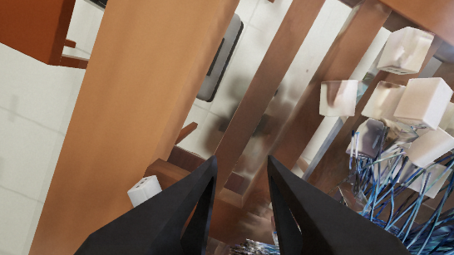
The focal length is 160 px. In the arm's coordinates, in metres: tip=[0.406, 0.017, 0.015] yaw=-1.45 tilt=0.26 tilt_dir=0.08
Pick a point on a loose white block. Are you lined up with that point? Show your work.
Loose white block: pixel (331, 97)
Where the gripper would land: (242, 139)
Gap right in the image: about 0.081 m
Gap up in the image: about 0.044 m
Image right, in the arm's axes = (cos(yaw), sin(yaw)) = (cos(-1.45), sin(-1.45)) = (0.121, -0.993)
Image up, in the arm's axes = (-sin(yaw), cos(yaw)) = (0.993, 0.121)
Move = gap right * image right + gap up * image up = 0.081 * (0.121, -0.993) + 0.044 * (0.993, 0.121) = (0.053, -0.075) m
Target = tip + move = (0.406, 0.017) + (0.053, -0.075) = (0.459, -0.058) m
Distance to move = sqrt(0.053^2 + (-0.075)^2) = 0.092 m
Lined up (within 0.02 m)? 0.092 >= 0.02, so no
